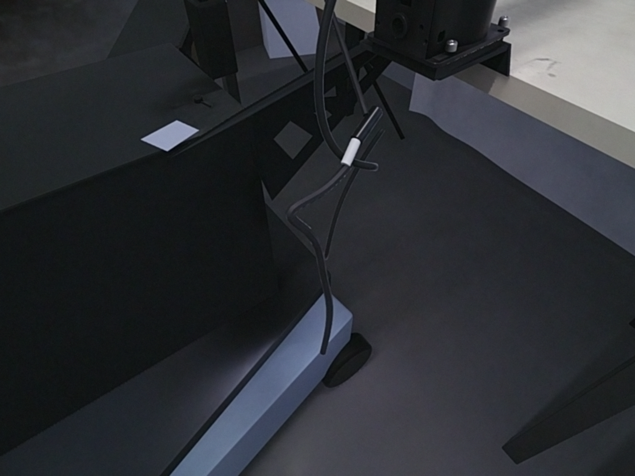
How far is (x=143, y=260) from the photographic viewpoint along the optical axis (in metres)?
0.50

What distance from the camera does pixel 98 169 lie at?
1.287ft

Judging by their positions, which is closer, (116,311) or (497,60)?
(497,60)

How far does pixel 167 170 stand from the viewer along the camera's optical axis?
0.44 meters

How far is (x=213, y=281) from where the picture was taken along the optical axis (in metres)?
0.61

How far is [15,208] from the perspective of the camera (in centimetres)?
36.4

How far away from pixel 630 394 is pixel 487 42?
48.6cm

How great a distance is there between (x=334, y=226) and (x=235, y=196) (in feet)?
0.76

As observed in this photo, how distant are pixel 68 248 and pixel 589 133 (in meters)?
0.52

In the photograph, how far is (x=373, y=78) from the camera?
0.44 metres

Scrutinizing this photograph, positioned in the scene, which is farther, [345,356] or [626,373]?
[345,356]

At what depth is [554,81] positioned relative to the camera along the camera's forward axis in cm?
33.1

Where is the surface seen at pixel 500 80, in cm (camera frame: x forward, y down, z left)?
(35.0, -14.7, -17.0)

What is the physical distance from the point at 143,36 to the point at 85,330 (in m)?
0.46

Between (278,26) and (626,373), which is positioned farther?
(278,26)

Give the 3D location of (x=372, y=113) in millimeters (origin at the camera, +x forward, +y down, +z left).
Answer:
(273, -90, -40)

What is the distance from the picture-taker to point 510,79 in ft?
1.12
